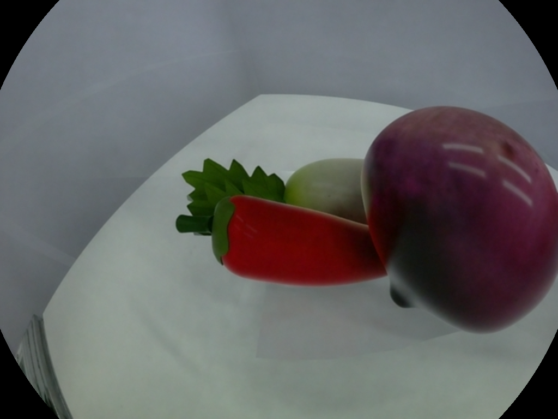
Let me know the depth of the red chili pepper at pixel 337,253. Measure in cm. Answer: Approximately 7.0 cm
How far away from the viewer does the purple onion at pixel 499,222 sit? Measure in cm. Answer: Approximately 2.2 cm
Estimate, in the real 3D scene, the distance from the red chili pepper at pixel 337,253 to the purple onion at pixel 499,222. Measure in cm. Answer: Approximately 5.4 cm
what is distance of point 241,178 to the camera
Measure in cm. Answer: Approximately 11.1 cm
Which one is more distant from the lens: point 401,129 or point 322,261? Answer: Point 322,261
the depth at point 361,238? Measure in cm. Answer: Approximately 7.7 cm
Roughly how far is point 361,241 from point 322,261 in the actual scene? Measure in cm. Answer: Approximately 2.0 cm
does point 361,241 exceed 4 cm in distance from the camera Answer: Yes
